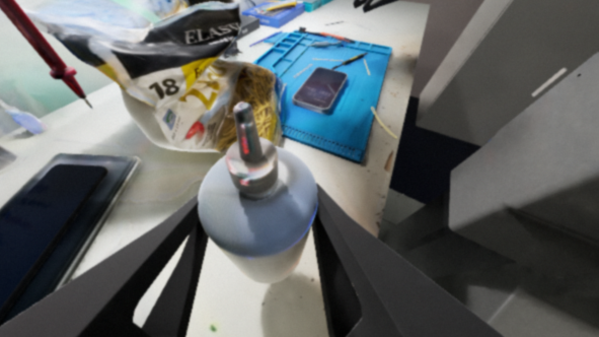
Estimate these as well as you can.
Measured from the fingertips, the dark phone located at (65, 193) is 27.9 cm away.
